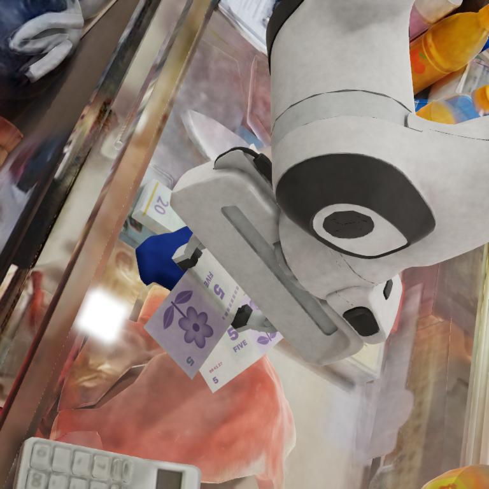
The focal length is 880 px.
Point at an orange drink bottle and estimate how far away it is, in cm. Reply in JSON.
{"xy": [454, 34], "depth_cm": 110.0}
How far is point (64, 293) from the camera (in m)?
0.81
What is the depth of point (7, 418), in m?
0.74
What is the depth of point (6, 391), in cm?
95.3
